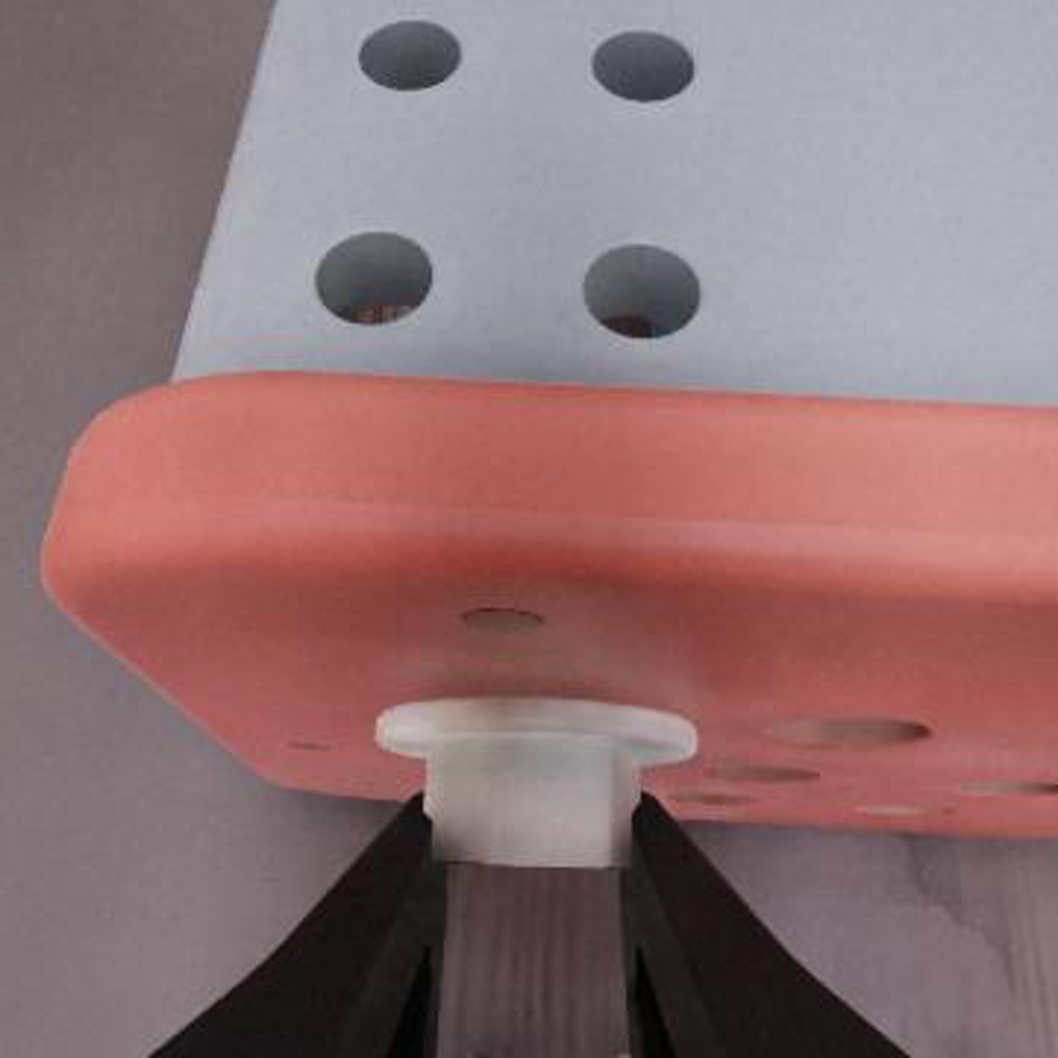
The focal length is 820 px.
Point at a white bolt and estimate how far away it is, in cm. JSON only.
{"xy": [527, 780], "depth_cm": 7.4}
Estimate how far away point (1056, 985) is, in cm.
17.7
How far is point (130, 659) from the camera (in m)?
0.073
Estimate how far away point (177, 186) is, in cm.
27.1
